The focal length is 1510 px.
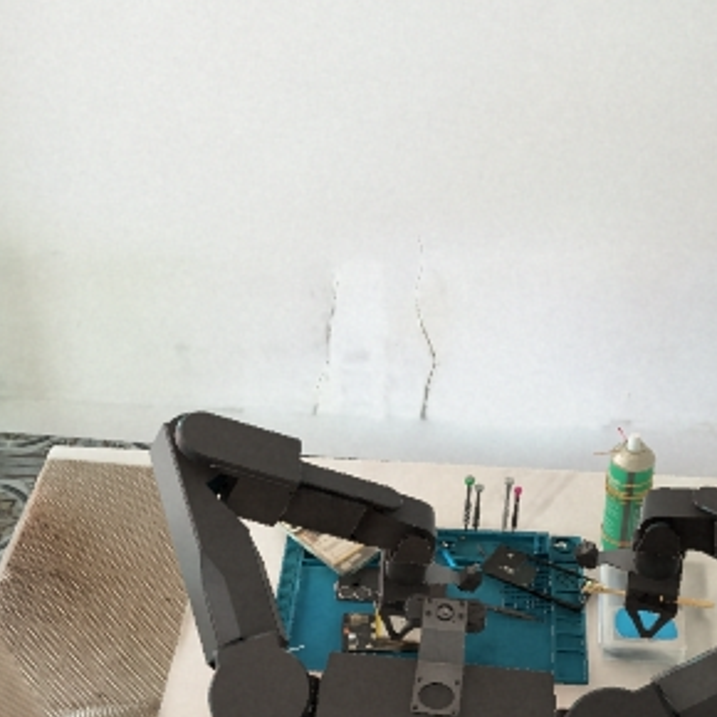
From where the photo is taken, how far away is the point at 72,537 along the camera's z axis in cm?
232.3

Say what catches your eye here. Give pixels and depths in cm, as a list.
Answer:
- translucent plastic box (671, 651): 207.9 cm
- brown woven placemat (38, 644): 213.9 cm

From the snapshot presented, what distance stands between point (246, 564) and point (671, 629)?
65.6cm

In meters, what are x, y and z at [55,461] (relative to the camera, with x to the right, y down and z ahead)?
(-0.499, 0.169, 2.474)

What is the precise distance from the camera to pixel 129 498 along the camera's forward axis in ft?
7.867

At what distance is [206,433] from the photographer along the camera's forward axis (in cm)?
190.5

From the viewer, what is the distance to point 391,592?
2040 mm

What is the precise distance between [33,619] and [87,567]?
0.416 ft

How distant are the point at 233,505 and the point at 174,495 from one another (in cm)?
9.4

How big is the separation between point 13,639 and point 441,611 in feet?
2.417

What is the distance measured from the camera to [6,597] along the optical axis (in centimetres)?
221.8

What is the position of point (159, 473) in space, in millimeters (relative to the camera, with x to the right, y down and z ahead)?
(-255, 147, 1924)

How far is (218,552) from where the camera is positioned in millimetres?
1811

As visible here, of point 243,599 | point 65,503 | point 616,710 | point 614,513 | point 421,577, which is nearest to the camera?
point 616,710

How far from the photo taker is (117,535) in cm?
232.7

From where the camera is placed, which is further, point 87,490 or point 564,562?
point 87,490

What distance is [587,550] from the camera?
1.955 m

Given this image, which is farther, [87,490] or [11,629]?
[87,490]
